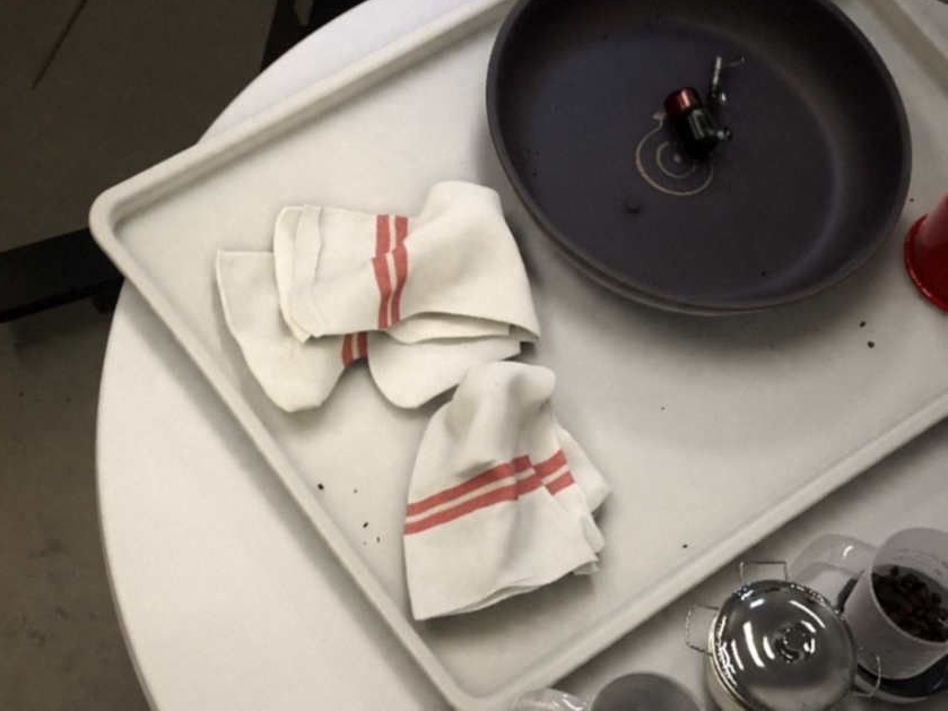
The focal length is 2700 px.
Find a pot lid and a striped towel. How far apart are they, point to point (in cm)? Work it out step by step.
Pot lid: pixel (789, 667), depth: about 173.8 cm
Striped towel: pixel (468, 502), depth: about 176.3 cm
Offset across the image: about 23.1 cm
Depth offset = 176.3 - 173.8 = 2.5 cm
Straight-line distance = sqrt(offset across the image^2 + depth offset^2) = sqrt(23.1^2 + 2.5^2) = 23.2 cm
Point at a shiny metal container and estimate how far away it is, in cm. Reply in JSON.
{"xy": [713, 642], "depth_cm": 174.9}
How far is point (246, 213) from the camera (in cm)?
188.5
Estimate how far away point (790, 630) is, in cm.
174.4
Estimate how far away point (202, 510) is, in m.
1.777
